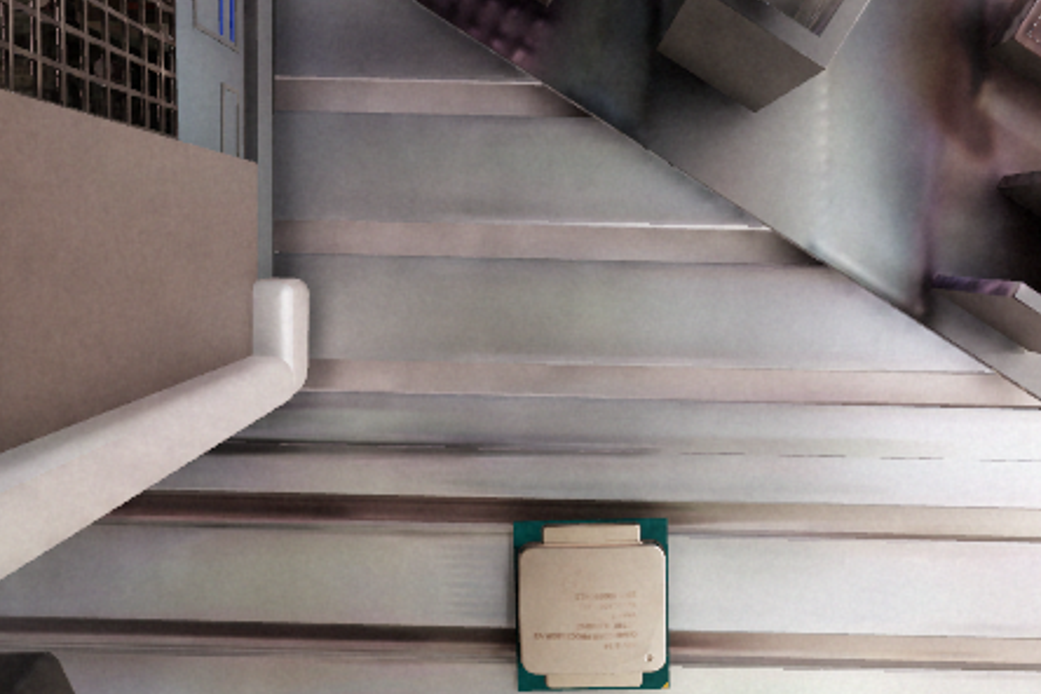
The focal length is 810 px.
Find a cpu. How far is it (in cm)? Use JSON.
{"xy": [589, 575], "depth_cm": 23.7}
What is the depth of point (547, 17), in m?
0.224
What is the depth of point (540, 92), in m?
0.238
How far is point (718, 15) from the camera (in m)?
0.177
